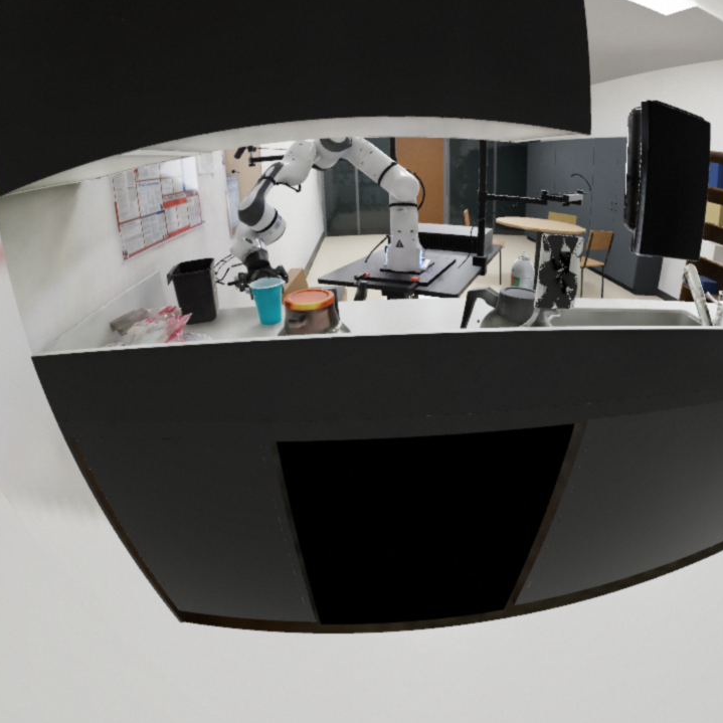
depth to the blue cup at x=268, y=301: 41.3in.
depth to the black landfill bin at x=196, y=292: 42.4in.
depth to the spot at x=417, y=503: 32.9in.
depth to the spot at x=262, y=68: 16.9in.
